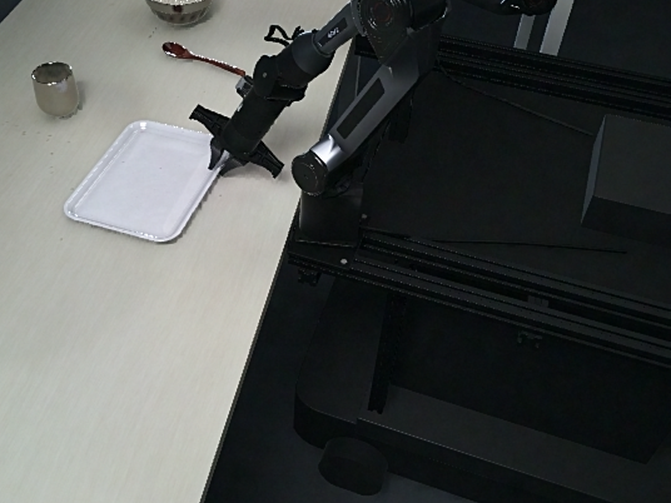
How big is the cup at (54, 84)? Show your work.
True size ≈ 9.7 cm
Edge pixels: (50, 62), (61, 116)
Size in the image = √((61 - 50)² + (116 - 62)²) = 55 px
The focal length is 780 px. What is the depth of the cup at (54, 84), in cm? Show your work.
Distance from the camera = focal length · true size / size in the image = 780 · 9.7 / 55 = 137.6 cm
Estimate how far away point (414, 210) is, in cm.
129.2
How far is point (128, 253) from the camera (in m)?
1.160
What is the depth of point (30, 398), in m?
0.985
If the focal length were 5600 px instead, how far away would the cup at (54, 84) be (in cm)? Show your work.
Distance from the camera = focal length · true size / size in the image = 5600 · 9.7 / 55 = 987.6 cm
